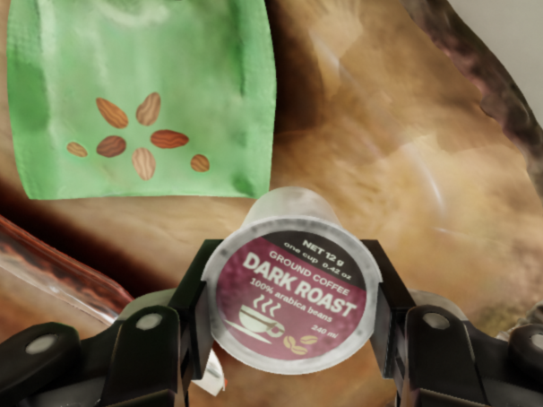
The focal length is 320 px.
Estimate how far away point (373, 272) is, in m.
0.084
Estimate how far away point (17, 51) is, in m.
0.124
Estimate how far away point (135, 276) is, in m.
0.164
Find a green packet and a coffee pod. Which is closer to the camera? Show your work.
Green packet: pixel (81, 88), depth ≈ 11.9 cm
Coffee pod: pixel (306, 283), depth ≈ 8.3 cm
Depths: 8.3 < 11.9
Closer: coffee pod
